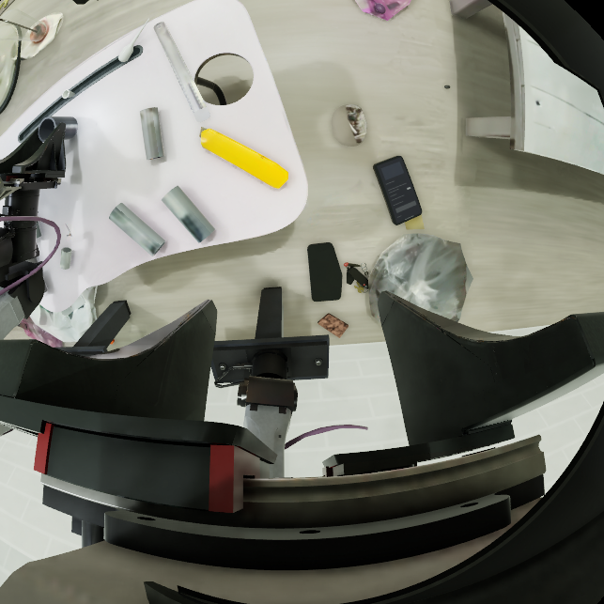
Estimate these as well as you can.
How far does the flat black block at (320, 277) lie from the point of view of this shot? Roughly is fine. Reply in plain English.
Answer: About 74 centimeters from the camera.
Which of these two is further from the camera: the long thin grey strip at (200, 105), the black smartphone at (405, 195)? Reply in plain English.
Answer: The black smartphone is the more distant one.
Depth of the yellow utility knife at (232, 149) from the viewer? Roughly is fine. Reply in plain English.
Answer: The camera is 36 centimeters from the yellow utility knife at (232, 149).
